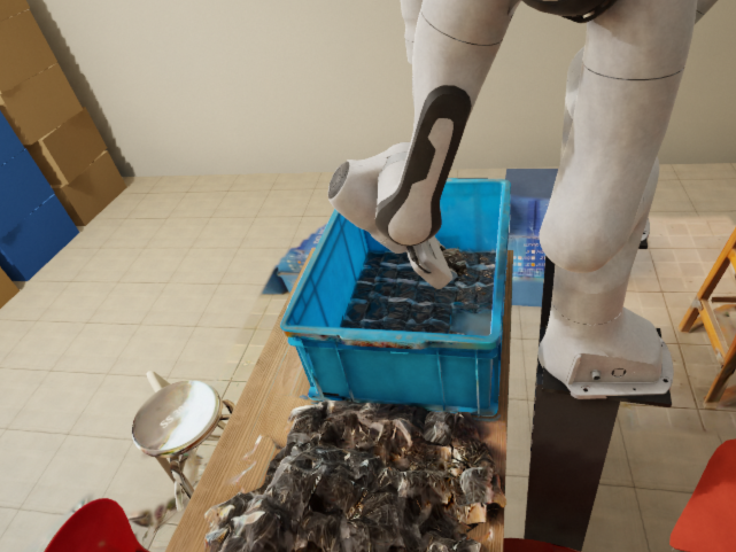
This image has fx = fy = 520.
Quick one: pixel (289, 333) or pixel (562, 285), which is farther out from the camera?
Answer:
pixel (289, 333)
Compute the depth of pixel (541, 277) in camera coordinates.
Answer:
2188 mm
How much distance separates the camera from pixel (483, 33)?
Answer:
608 mm
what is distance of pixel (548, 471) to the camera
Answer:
1077 mm
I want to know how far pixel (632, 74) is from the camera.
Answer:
549 mm
